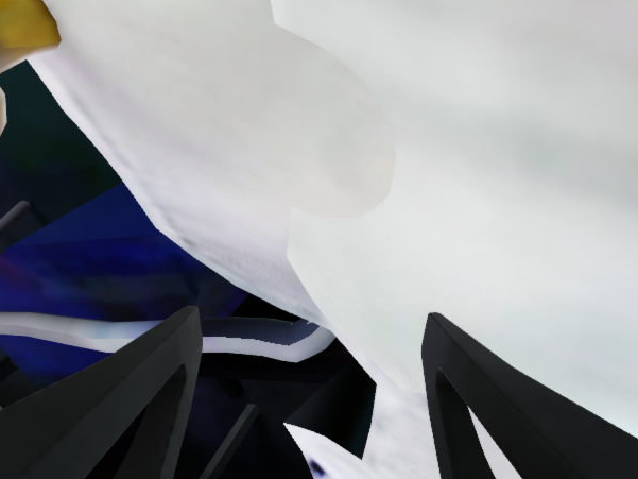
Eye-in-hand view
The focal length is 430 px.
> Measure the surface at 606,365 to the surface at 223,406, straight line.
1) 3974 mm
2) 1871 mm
2
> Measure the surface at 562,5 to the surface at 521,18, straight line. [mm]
8 mm.
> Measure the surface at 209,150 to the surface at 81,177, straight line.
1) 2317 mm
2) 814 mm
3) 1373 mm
3
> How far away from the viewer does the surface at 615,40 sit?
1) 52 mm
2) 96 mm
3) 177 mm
2
